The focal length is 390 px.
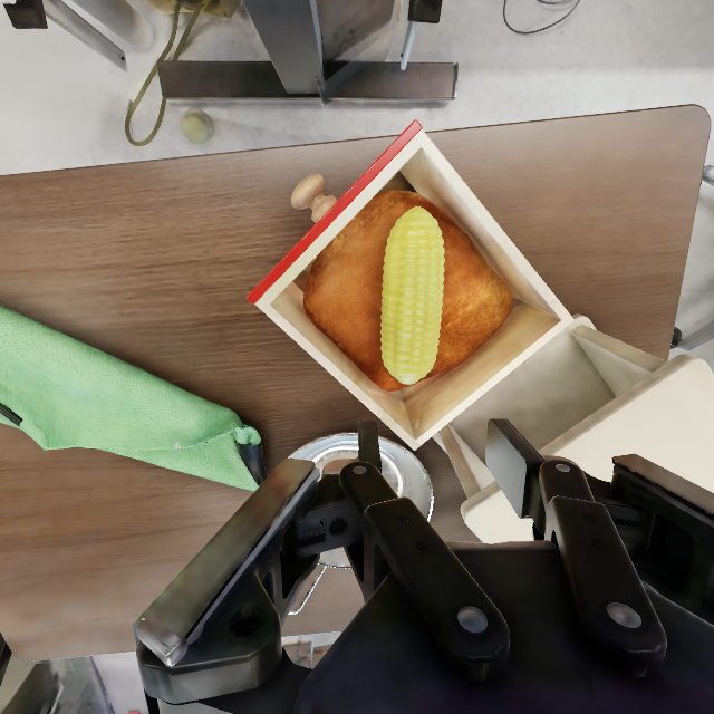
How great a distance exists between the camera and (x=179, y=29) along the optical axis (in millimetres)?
799

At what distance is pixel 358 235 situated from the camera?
0.22 m

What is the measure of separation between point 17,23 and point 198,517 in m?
0.39

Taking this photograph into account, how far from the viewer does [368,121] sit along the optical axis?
0.86 metres

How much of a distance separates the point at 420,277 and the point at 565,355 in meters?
0.17

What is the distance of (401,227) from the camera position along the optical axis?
19.3 cm

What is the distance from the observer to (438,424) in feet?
0.74

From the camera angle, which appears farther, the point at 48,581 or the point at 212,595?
the point at 48,581

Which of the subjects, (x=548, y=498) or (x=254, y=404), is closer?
(x=548, y=498)

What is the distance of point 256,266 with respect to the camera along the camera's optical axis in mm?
280

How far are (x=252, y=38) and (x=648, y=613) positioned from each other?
1050 millimetres

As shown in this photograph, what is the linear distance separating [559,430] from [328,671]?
1.015 ft

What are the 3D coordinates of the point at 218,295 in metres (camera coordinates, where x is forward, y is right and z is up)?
(0.286, -0.101, 0.045)

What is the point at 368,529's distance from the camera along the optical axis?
95 millimetres

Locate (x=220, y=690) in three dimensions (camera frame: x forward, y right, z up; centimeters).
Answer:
(6.5, -2.3, -5.5)

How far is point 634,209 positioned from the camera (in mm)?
274

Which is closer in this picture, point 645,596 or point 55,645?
point 645,596
